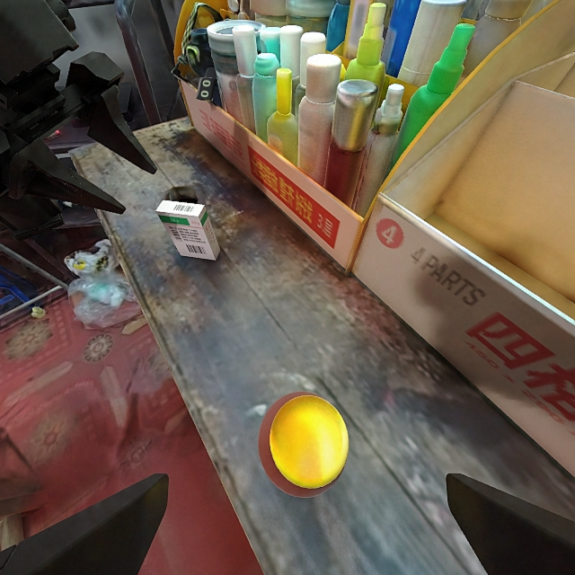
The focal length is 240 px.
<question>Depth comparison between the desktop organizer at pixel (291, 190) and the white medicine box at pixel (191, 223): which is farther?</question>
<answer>desktop organizer</answer>
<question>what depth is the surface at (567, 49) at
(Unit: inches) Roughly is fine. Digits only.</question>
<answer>10</answer>
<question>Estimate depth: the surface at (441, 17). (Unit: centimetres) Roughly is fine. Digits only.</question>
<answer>22</answer>
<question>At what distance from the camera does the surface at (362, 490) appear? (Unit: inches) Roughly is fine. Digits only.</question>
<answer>8</answer>
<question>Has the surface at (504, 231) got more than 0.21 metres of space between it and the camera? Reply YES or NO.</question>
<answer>YES.</answer>
